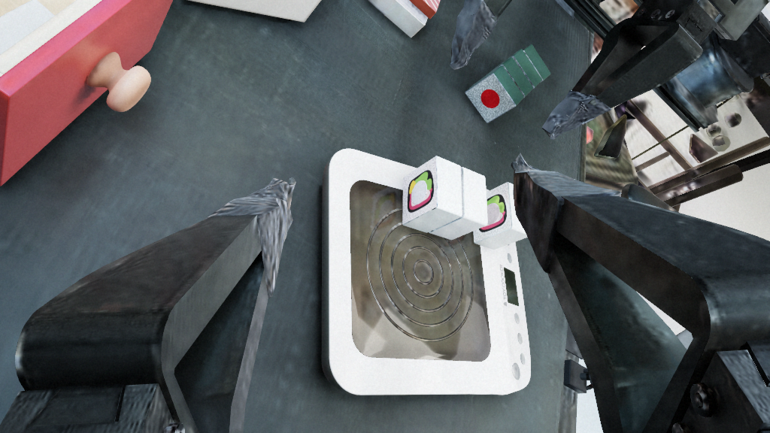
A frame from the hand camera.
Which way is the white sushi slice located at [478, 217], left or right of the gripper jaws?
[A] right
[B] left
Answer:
A
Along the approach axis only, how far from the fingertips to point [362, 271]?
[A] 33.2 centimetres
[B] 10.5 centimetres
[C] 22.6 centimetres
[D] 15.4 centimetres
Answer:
B
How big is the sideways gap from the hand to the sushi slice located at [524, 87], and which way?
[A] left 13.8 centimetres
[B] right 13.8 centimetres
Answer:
B
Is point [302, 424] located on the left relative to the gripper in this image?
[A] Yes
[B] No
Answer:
A
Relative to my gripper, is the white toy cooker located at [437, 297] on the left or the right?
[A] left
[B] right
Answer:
B
